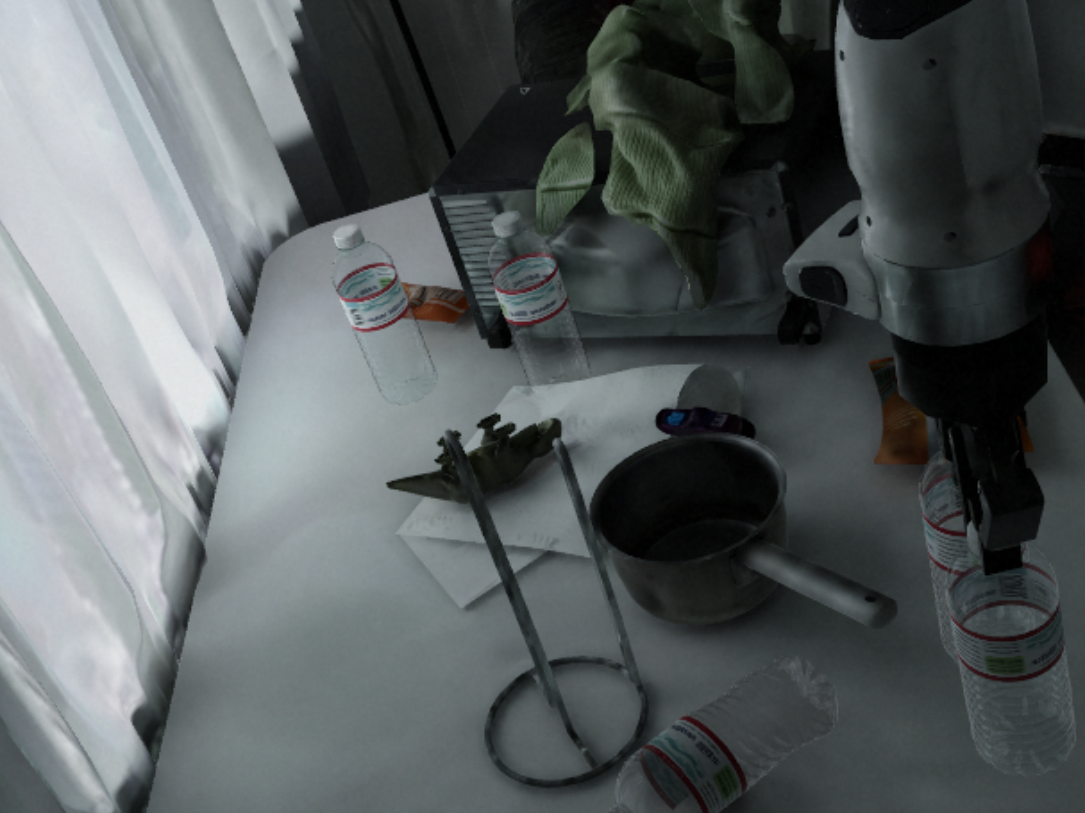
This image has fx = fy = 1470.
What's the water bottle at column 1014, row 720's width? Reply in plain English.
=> Looks like 60 mm.
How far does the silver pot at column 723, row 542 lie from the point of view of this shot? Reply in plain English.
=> Maybe 1194 mm.
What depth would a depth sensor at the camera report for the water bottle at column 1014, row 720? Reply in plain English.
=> Around 898 mm.
